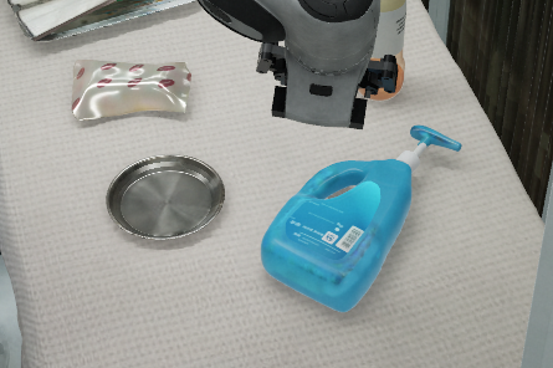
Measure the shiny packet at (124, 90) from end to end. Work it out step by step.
Actual span ≈ 15.3 cm
Edges: (72, 90), (190, 90)
Span in the image = 190 − 72 = 118 px
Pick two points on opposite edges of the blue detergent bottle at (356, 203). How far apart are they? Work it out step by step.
Actual span ≈ 13.0 cm
Edges: (313, 175), (399, 232)
Span in the image = √((399 − 313)² + (232 − 175)²) = 103 px
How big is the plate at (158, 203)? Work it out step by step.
Actual span ≈ 14.4 cm
Edges: (105, 197), (224, 197)
Span in the image = 224 − 105 = 119 px
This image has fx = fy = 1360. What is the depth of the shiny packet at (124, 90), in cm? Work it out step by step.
Distance from the camera = focal length × actual span ÷ span in the image = 1360 × 15.3 ÷ 118 = 176.3 cm
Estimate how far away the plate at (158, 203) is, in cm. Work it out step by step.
Distance from the camera = focal length × actual span ÷ span in the image = 1360 × 14.4 ÷ 119 = 164.6 cm
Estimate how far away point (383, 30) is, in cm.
171.0
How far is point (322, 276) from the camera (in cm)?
152.1
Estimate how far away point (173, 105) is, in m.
1.753
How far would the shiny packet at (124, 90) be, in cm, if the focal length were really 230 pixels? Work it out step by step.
Distance from the camera = focal length × actual span ÷ span in the image = 230 × 15.3 ÷ 118 = 29.8 cm
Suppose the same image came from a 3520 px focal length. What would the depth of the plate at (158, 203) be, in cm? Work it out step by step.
Distance from the camera = focal length × actual span ÷ span in the image = 3520 × 14.4 ÷ 119 = 425.9 cm
